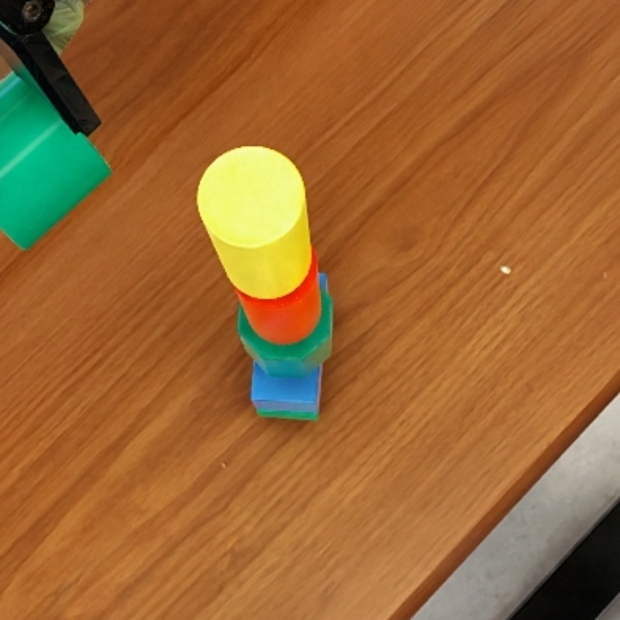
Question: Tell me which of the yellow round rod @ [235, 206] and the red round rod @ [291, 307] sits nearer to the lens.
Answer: the yellow round rod

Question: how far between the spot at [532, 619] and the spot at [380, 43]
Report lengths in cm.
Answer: approximately 81.7cm

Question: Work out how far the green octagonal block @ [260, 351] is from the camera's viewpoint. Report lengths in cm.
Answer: approximately 36.8cm

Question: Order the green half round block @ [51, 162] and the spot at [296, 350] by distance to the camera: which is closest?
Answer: the green half round block @ [51, 162]

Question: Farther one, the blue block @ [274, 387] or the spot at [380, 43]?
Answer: the spot at [380, 43]

